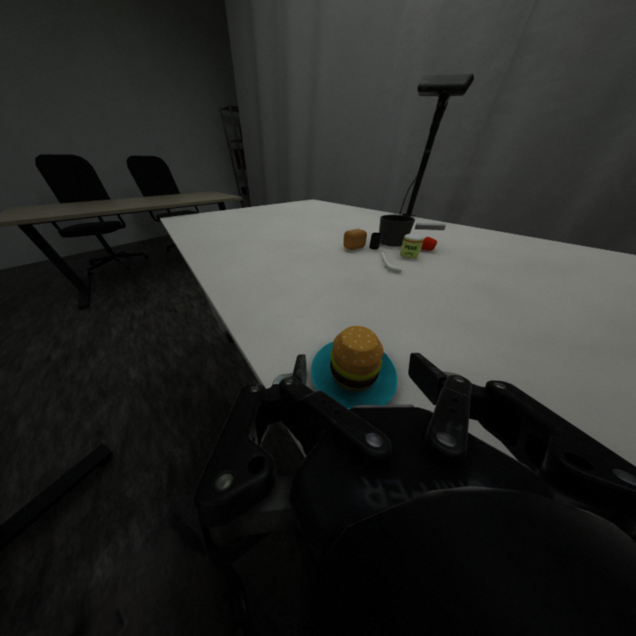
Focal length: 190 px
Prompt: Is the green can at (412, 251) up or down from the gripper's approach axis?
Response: up

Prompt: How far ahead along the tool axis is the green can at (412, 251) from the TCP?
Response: 34cm

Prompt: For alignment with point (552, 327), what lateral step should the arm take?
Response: right: 32cm

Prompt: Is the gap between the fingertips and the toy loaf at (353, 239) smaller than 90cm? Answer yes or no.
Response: yes

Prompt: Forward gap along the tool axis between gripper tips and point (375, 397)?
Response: 1cm

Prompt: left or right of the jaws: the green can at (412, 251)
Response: right

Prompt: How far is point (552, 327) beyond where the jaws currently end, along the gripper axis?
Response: 11cm

